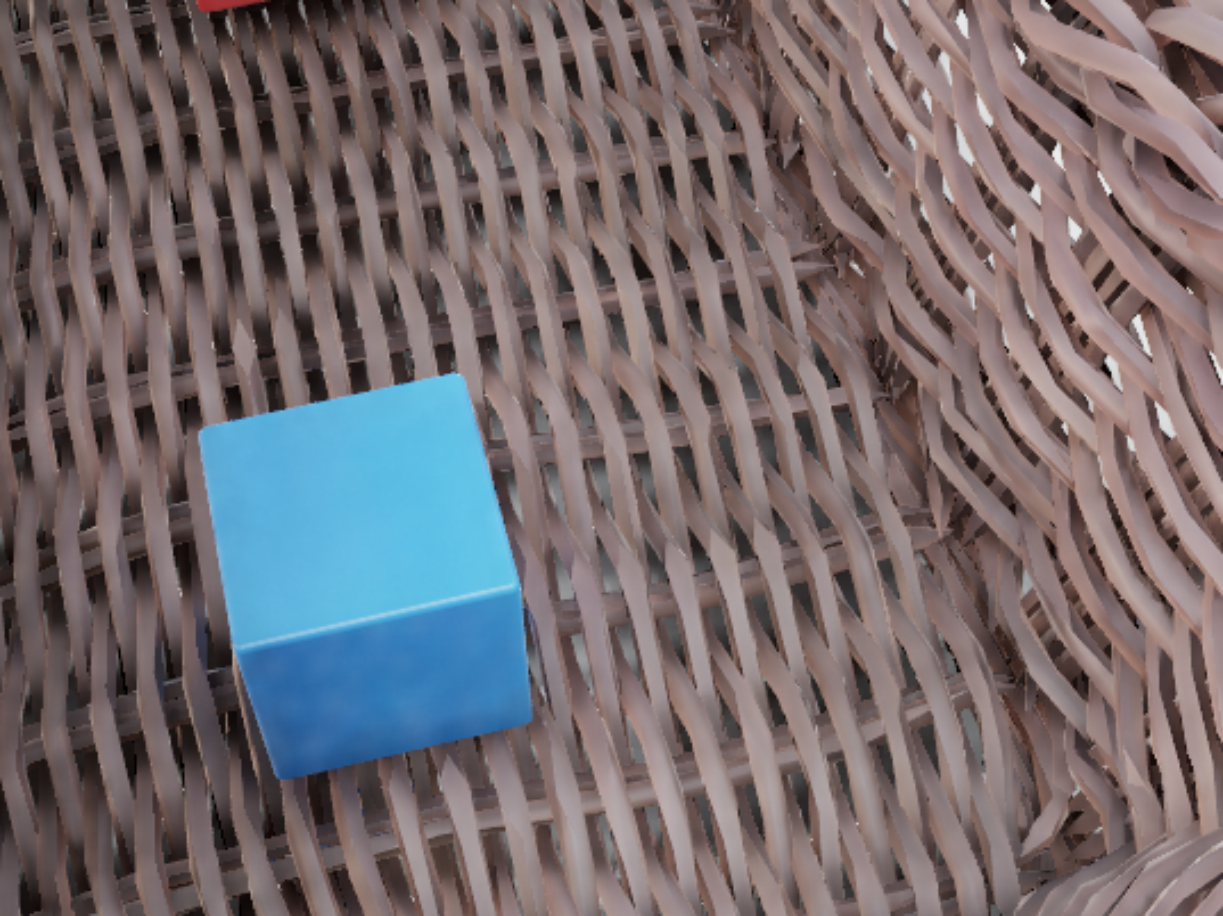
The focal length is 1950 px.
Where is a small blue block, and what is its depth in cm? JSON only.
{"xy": [333, 627], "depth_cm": 19.3}
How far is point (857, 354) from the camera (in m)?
0.259
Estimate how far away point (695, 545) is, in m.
0.251
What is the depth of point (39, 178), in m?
0.280
